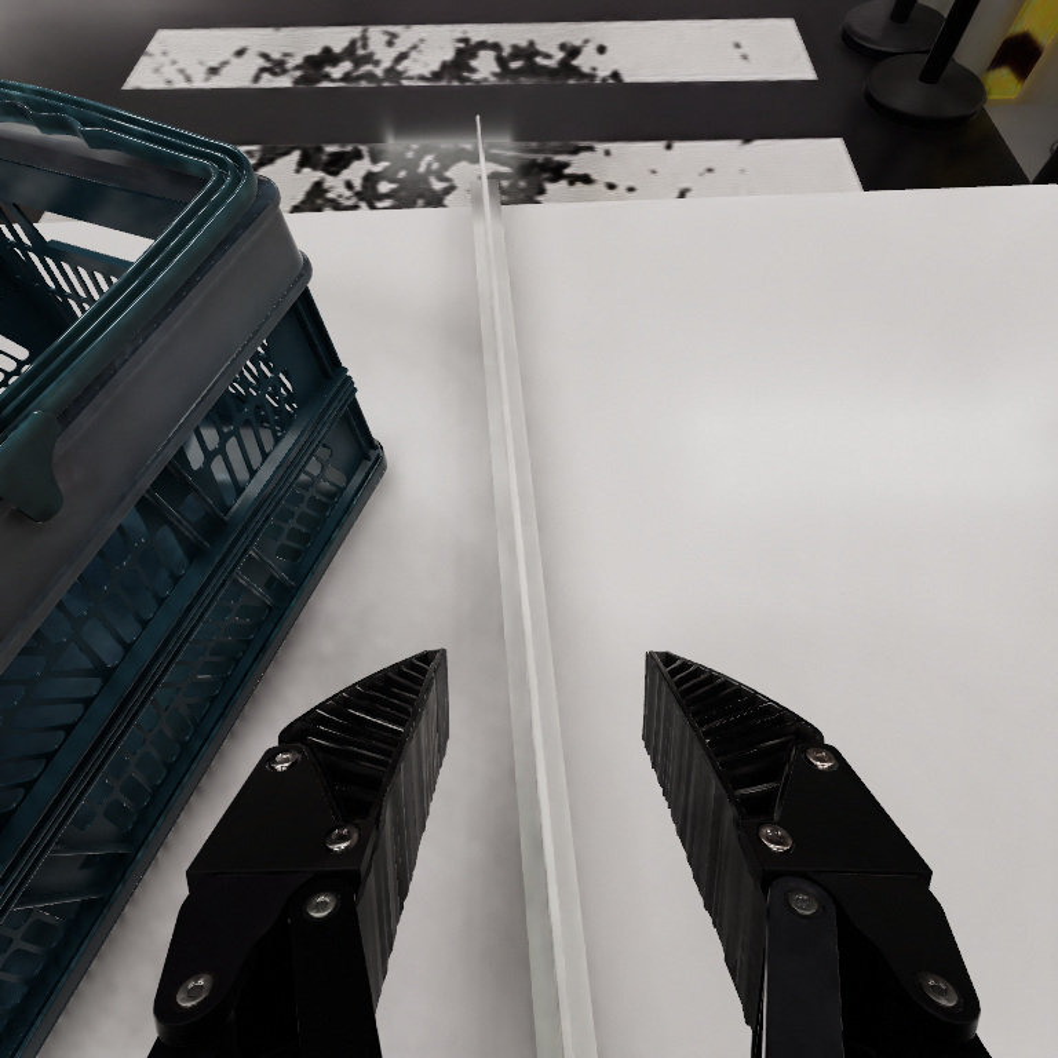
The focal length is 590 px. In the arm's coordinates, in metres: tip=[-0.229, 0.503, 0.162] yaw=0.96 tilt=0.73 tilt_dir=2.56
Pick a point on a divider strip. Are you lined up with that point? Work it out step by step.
Divider strip: pixel (575, 1039)
Spot straight below the gripper: (546, 747)
Offset right in the picture ≈ 0.009 m
Offset up in the picture ≈ -0.097 m
Picture right, in the arm's axes = (cos(yaw), sin(yaw)) = (cos(0.96), sin(0.96)) = (0.574, 0.819)
Picture up, in the arm's axes = (-sin(yaw), cos(yaw)) = (-0.819, 0.574)
Move = offset right · picture right + offset up · picture up = 0.009 · (0.574, 0.819) + (-0.097) · (-0.819, 0.574) = (0.085, -0.048) m
New position = tip + move = (-0.229, 0.503) + (0.085, -0.048) = (-0.144, 0.455) m
Length of the move = √(0.085² + (-0.048)²) = 0.098 m
Lined up (within 0.02 m)? 0.098 ≥ 0.02, so no
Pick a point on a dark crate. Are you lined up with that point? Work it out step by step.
Dark crate: pixel (130, 704)
Spot straight below the gripper: (546, 747)
Offset right in the picture ≈ -0.137 m
Offset up in the picture ≈ 0.004 m
Picture right, in the arm's axes = (cos(yaw), sin(yaw)) = (cos(0.96), sin(0.96)) = (0.574, 0.819)
Picture up, in the arm's axes = (-sin(yaw), cos(yaw)) = (-0.819, 0.574)
Move = offset right · picture right + offset up · picture up = -0.137 · (0.574, 0.819) + 0.004 · (-0.819, 0.574) = (-0.082, -0.110) m
New position = tip + move = (-0.229, 0.503) + (-0.082, -0.110) = (-0.311, 0.393) m
Length of the move = √((-0.082)² + (-0.110)²) = 0.137 m
Lined up (within 0.02 m)? 0.137 ≥ 0.02, so no
